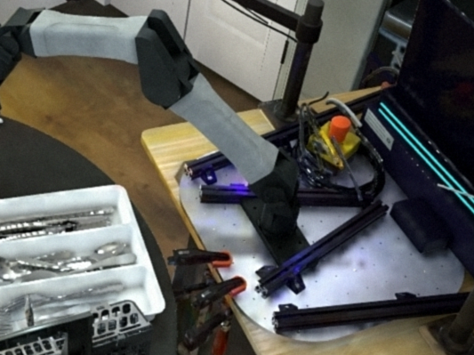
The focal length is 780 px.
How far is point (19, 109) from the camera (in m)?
2.73
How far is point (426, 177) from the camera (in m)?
1.47
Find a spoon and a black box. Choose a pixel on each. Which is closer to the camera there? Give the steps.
Spoon: pixel (36, 276), depth ≈ 127.6 cm
Black box: pixel (409, 211), depth ≈ 145.3 cm
Depths: 127.6 < 145.3
Closer: spoon
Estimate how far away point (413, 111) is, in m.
1.53
